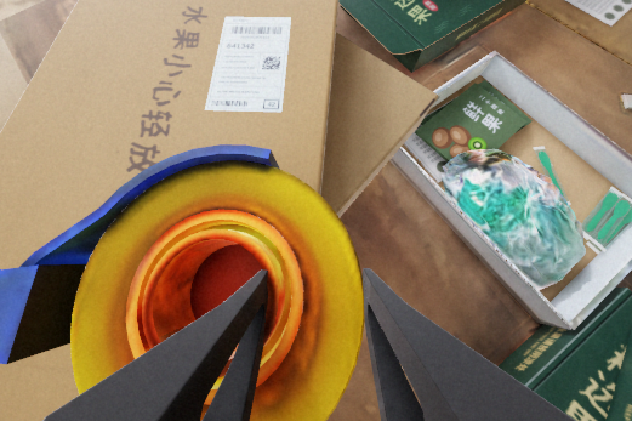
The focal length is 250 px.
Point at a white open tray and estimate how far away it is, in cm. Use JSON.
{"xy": [581, 165], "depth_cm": 53.5}
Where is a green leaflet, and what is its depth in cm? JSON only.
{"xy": [445, 129], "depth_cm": 54.5}
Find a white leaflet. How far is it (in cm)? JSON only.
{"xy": [614, 1], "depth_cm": 69.8}
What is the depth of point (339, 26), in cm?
69.2
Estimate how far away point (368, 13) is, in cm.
60.7
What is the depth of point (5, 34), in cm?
70.9
